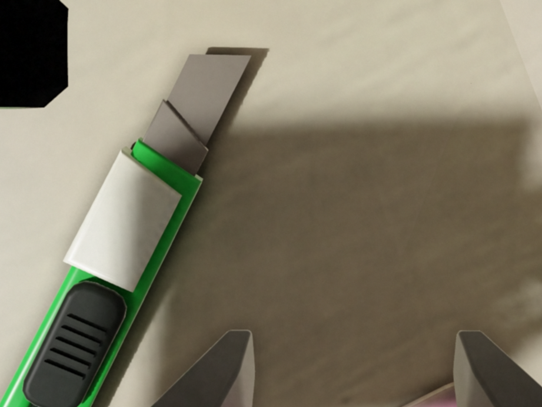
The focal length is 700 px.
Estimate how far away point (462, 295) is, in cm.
16.0
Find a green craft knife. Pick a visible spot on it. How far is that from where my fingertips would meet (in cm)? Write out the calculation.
Where the fingertips would meet: at (354, 354), depth ≈ 12.6 cm
Green craft knife: at (101, 285), depth ≈ 13.7 cm
Forward = object depth − fingertip depth = 13.7 − 12.6 = 1.1 cm
Right of the fingertips ≈ -5.0 cm
Down from the fingertips ≈ -1.2 cm
Total distance = √(forward² + right² + down²) = √(1.1² + (-5.0)² + (-1.2)²) = 5.3 cm
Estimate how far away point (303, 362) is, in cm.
15.7
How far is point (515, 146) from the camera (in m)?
0.15
